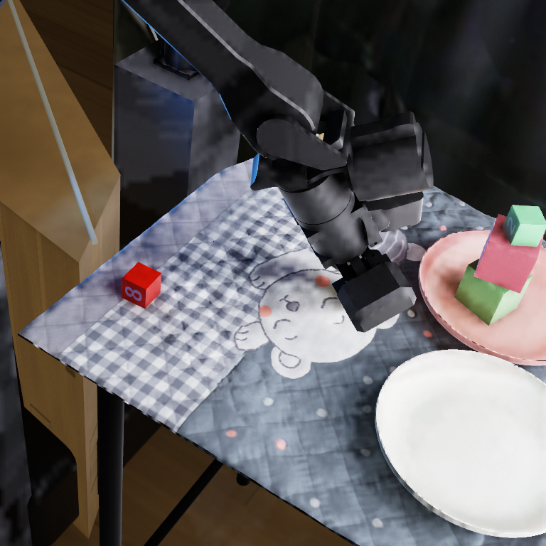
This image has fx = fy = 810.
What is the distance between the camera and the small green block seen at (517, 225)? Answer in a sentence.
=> It's about 31 inches away.
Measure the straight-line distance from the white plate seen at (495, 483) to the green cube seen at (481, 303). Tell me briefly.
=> approx 8 inches
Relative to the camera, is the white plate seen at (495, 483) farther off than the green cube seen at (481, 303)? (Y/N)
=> N.
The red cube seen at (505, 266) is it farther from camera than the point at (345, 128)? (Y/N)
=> Y.
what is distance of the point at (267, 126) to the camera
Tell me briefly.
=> Approximately 25 inches.
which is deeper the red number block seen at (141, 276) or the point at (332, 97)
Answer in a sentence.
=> My answer is the red number block seen at (141, 276).
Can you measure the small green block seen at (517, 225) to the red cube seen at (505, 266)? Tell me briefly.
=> Straight line: 2 inches.
